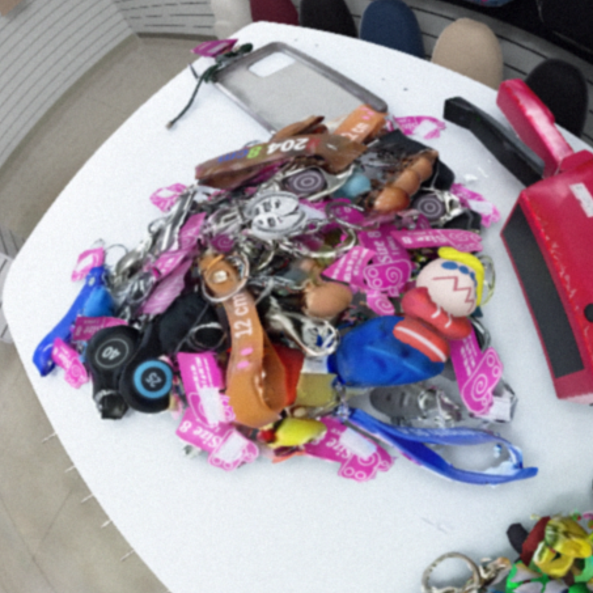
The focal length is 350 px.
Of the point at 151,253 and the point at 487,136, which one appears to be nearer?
the point at 487,136

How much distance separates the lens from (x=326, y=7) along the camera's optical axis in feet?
3.946

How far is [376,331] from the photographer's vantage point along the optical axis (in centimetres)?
15.7

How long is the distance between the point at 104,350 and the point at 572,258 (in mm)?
284

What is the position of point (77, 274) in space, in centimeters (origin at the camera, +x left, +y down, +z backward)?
(19.4, -2.5, -27.4)

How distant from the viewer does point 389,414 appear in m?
0.177

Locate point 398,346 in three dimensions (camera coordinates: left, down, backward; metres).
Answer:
(-0.045, 0.022, -0.150)

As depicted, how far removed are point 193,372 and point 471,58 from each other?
53.89 inches

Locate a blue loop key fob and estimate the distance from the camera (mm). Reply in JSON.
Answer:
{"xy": [397, 435], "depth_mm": 156}

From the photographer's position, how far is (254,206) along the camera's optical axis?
18.0 centimetres

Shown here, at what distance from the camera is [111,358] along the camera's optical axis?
0.213 m

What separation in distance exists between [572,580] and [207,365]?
0.223m

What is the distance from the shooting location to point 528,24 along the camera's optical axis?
0.771m

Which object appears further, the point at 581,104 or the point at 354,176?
the point at 581,104

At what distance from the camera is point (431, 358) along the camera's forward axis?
14.6cm

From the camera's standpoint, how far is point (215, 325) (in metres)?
0.178

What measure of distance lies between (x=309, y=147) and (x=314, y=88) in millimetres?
140

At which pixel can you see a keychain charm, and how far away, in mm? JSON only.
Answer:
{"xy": [449, 284], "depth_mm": 149}

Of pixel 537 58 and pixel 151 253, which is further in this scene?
pixel 537 58
